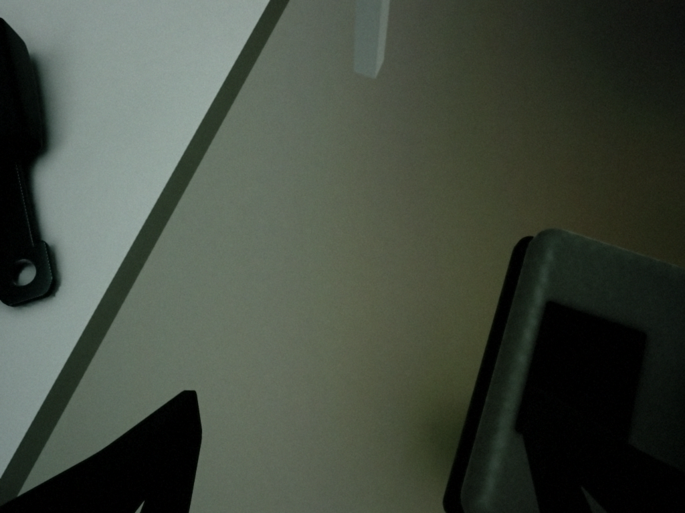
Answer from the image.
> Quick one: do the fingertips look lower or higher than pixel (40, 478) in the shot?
The fingertips are higher in the shot.
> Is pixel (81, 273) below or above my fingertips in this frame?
In the frame, pixel (81, 273) is above the fingertips.
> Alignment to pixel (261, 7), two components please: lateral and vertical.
55 mm left and 75 mm up.
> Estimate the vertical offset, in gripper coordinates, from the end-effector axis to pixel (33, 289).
In gripper coordinates, the vertical correction needed to align with pixel (33, 289) is 52 mm down.
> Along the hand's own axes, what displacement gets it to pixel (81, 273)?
Move 141 mm left, 48 mm down and 158 mm forward.
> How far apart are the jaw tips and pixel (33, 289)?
About 225 mm.
